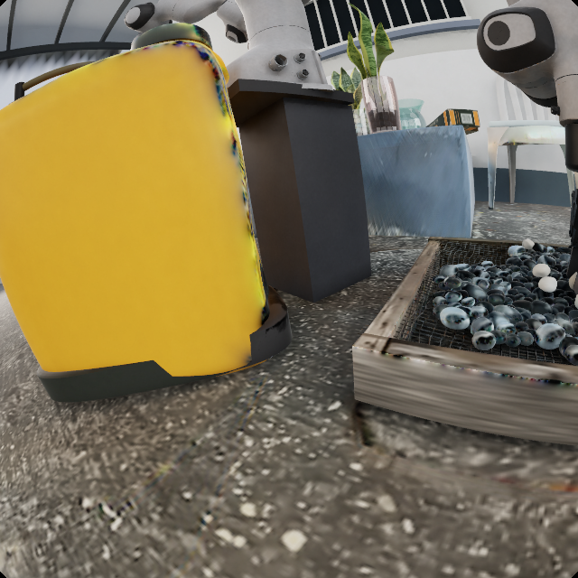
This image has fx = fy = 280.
1. Tell me how far into the scene the yellow container at (116, 172) sits, measured from the camera. In cm, please.
About 19.0 centimetres.
2. Which object, the wooden mesh tray at (539, 401) or the white plastic chair at (546, 129), has more distance to the camera?
The white plastic chair.
3. Estimate the distance that separates the wooden mesh tray at (539, 401) and the yellow container at (116, 172). In cm, please.
About 35.8 centimetres.
4. Taking depth into account, what's the distance between the pinkish-brown glass vase at (377, 107) and the white plastic chair at (546, 129) in cm?
About 84.5 centimetres.
5. Check which of the surface at (489, 280) and the pinkish-brown glass vase at (377, 107) is farther from the camera.
The pinkish-brown glass vase at (377, 107).
6. Is the surface at (103, 69) nearer the camera than the surface at (506, 247), or is it the reverse?
The surface at (103, 69).
7. How far into the scene is the surface at (159, 515), counting from the camera in cm?
About 13.4 centimetres.
8. What distance is there between the surface at (159, 515) and the surface at (50, 188) in cm?
About 28.3 centimetres.
